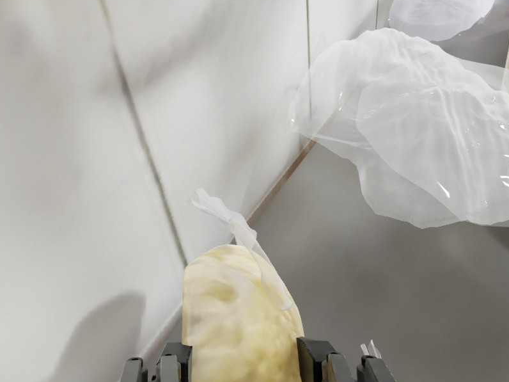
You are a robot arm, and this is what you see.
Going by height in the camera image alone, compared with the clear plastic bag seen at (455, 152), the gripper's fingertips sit lower.
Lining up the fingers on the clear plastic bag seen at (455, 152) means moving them 8.9in to the right and 5.3in up.
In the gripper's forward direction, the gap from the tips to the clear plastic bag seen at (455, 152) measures 7.0in.
